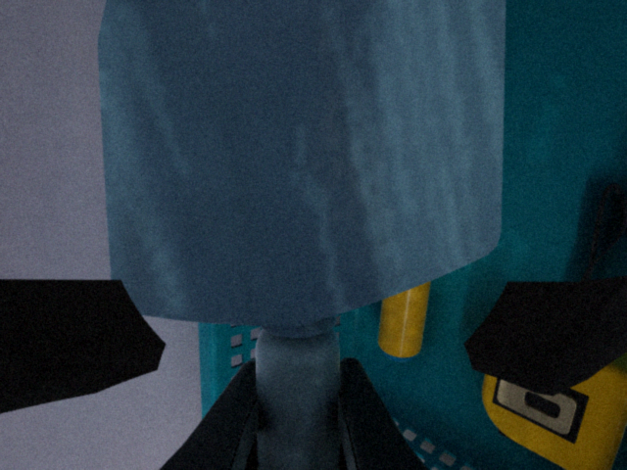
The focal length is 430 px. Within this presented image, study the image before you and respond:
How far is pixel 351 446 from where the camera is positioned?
7.1 cm

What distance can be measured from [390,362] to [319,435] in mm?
205

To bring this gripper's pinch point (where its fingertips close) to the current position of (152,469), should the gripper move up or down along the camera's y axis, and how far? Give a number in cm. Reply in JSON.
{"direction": "down", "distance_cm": 12.8}

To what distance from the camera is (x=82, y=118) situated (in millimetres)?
208

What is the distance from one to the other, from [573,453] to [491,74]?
0.179 metres

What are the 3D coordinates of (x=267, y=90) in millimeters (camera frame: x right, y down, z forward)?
(-7, -23, 68)

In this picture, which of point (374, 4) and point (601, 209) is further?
point (601, 209)

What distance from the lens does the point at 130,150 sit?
0.075m

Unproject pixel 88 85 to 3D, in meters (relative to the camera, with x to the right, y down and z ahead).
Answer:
(-0.106, -0.071, 0.206)

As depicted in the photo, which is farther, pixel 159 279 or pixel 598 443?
pixel 598 443

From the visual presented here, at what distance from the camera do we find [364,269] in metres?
0.076

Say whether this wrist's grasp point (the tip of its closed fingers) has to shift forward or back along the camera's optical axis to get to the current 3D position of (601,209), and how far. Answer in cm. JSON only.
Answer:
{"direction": "forward", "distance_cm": 6.9}

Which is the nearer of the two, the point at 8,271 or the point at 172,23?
the point at 172,23

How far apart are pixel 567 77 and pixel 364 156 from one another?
156 millimetres

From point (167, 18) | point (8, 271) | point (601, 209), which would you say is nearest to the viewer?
point (167, 18)

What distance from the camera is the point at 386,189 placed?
7.3 centimetres

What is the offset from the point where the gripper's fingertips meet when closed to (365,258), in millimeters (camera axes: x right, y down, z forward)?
(12, -30, -31)

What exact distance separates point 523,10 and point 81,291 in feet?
0.725

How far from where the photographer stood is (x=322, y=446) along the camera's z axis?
0.086 metres

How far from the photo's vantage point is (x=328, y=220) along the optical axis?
7.3 cm

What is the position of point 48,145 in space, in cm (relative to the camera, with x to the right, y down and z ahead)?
(-12.2, -4.1, 20.1)

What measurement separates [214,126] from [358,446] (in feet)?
0.185

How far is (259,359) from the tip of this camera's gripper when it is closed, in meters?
0.025

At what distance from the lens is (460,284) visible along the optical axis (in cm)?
23.4

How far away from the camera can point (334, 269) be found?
0.247 feet

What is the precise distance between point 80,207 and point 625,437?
27.7cm

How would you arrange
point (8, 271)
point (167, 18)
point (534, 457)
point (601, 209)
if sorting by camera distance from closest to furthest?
1. point (167, 18)
2. point (601, 209)
3. point (8, 271)
4. point (534, 457)
